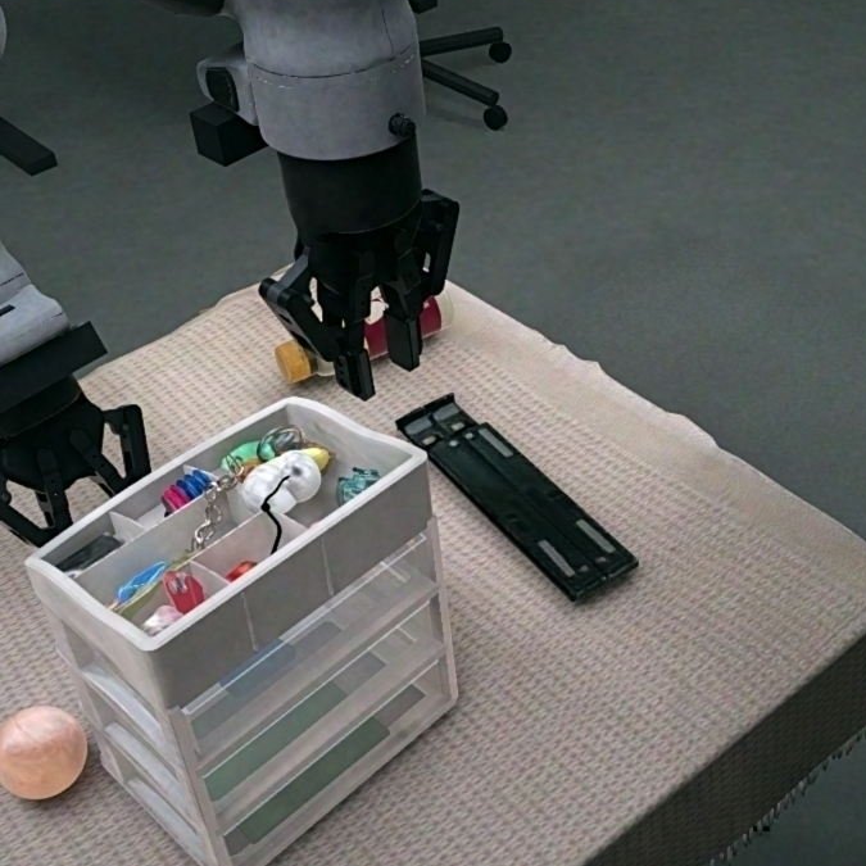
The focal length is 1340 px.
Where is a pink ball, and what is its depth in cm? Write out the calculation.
Pixel: (33, 733)
Endpoints: (43, 705), (43, 798)
Size in the image = 798 - 705 = 93 px
Physical size ≈ 6.1 cm
Depth = focal length · physical size / size in the image = 1340 · 6.1 / 93 = 87.9 cm
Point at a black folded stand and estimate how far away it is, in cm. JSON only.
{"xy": [590, 562], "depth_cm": 107.2}
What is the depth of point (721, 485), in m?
1.148
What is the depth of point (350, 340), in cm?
76.8
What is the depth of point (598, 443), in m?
1.199
